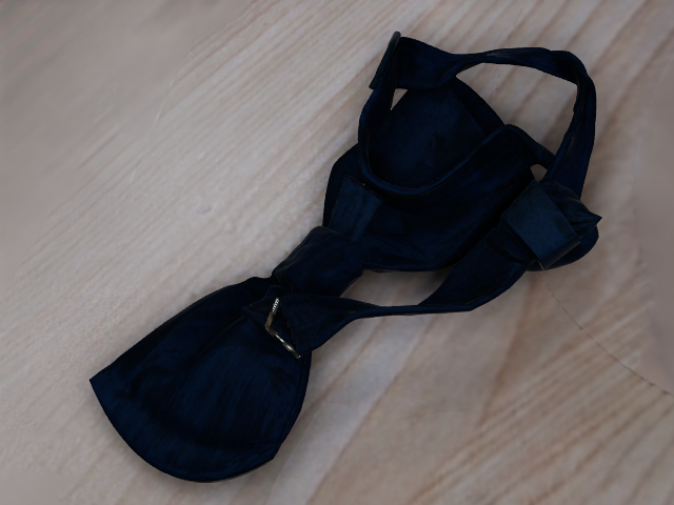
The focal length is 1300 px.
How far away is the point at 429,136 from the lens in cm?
31.4

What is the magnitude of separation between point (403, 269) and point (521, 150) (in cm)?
4.0

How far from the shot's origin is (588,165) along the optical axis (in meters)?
0.309

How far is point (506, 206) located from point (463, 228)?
0.013 metres

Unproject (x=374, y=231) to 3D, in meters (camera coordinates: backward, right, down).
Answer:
(-0.307, 0.009, -0.005)

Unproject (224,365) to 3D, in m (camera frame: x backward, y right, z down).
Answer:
(-0.301, -0.026, 0.026)

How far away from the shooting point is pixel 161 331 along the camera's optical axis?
310mm

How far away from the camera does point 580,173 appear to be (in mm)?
307

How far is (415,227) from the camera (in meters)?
0.311

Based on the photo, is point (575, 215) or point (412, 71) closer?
point (575, 215)

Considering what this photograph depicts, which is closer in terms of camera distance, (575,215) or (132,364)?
(575,215)

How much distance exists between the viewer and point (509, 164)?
30.9cm

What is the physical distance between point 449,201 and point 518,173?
0.018m

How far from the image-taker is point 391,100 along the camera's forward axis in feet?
1.012

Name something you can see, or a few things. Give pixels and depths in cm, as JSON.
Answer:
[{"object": "dark blue bow tie", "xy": [440, 167], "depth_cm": 31.1}]

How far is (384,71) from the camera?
0.985 feet

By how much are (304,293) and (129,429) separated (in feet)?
0.175
